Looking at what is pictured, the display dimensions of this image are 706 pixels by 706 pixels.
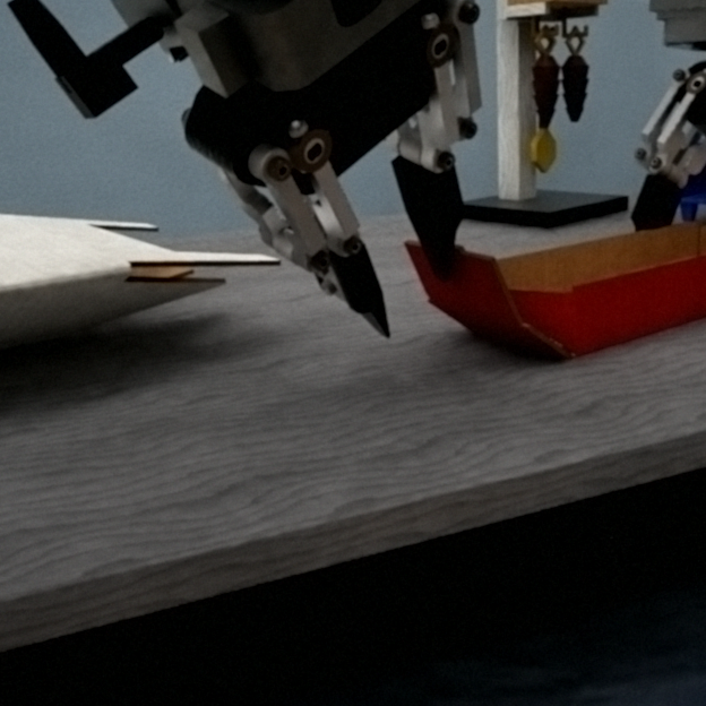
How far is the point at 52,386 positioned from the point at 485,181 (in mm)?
622

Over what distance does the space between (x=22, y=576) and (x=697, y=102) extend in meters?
0.388

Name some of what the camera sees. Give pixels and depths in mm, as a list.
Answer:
- tray [638, 270]: 353 mm
- clock stand [508, 204]: 681 mm
- weight [542, 91]: 639 mm

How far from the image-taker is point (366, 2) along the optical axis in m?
0.214

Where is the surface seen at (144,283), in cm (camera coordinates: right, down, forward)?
(-8.3, -2.8, 35.3)

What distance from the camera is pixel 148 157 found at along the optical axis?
2.569ft

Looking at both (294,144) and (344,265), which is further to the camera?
(344,265)

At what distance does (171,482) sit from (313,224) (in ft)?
0.282

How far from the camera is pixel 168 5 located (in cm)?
24.6

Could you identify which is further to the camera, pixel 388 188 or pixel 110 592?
pixel 388 188

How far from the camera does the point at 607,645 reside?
1.076 feet

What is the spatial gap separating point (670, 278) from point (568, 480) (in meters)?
0.152

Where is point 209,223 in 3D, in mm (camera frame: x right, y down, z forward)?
(-131, -120, 808)

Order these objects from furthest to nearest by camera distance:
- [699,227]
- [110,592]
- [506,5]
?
[506,5], [699,227], [110,592]

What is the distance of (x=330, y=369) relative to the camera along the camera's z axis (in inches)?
13.77

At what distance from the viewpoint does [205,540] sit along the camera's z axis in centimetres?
22.5

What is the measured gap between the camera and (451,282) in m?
0.345

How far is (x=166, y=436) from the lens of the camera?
0.962 feet
